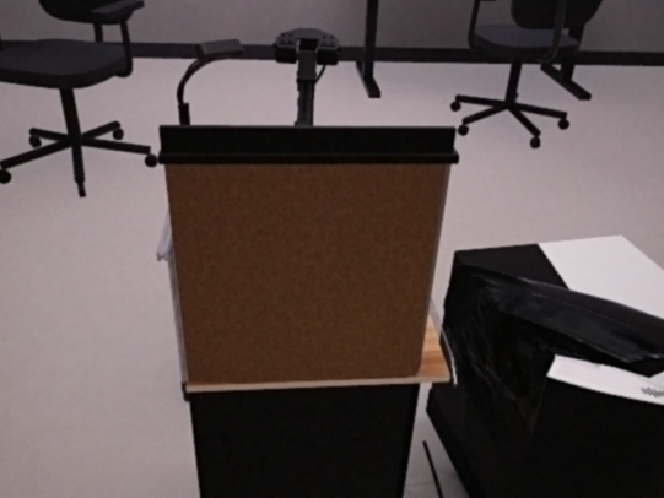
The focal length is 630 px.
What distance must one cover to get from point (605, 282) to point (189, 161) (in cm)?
91.5

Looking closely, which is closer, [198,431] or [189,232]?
[189,232]

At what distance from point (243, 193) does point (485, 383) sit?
0.737 meters

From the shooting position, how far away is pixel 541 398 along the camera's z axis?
3.498ft

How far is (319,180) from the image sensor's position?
761 mm

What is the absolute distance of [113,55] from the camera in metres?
2.525

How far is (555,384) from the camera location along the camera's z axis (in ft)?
3.442

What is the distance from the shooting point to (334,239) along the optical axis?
0.808 meters

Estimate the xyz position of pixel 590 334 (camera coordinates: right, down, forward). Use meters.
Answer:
(0.443, 0.146, 1.070)

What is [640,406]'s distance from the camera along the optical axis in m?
1.064

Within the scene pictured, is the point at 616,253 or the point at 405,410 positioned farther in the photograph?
the point at 616,253

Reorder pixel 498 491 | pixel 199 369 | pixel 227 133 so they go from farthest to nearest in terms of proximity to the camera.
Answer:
1. pixel 498 491
2. pixel 199 369
3. pixel 227 133

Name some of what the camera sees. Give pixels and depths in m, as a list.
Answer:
- black jacket [635,339]: 1.076 m

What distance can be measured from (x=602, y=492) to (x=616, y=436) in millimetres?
147

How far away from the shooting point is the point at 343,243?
813 mm

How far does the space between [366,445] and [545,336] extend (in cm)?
35.8

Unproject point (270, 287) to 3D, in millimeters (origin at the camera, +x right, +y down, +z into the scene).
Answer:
(-82, 52, 839)

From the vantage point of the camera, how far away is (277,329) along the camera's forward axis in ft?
2.883
